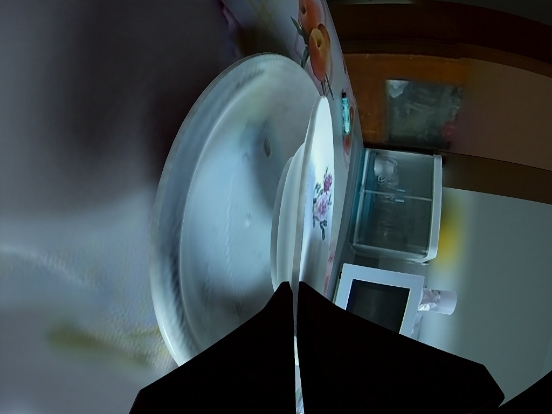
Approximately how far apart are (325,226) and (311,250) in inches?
1.16

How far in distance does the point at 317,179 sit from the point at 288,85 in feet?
0.26

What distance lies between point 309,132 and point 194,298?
88 millimetres

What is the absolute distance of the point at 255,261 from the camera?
0.592 ft

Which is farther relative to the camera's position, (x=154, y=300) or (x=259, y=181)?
(x=259, y=181)

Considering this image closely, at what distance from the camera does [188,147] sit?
0.07m

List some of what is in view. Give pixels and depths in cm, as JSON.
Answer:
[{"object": "clear rectangular container", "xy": [393, 194], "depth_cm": 71.5}, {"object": "cyan lighter", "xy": [345, 101], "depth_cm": 38.4}]

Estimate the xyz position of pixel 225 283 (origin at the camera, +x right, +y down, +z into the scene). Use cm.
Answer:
(-3.1, 4.7, 14.8)

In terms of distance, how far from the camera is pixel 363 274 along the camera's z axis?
59.4 centimetres

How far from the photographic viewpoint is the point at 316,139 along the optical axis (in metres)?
0.15

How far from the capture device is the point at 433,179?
67.6cm

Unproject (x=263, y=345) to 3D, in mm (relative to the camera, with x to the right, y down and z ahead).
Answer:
(-2, 23, 38)

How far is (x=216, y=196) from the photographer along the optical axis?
13.2 cm

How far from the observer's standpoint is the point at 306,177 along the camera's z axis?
0.08 m

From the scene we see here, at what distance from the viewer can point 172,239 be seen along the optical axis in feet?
0.23

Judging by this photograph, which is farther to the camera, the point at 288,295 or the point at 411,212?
the point at 411,212

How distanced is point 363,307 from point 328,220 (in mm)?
459

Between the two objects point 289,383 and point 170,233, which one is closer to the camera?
point 289,383
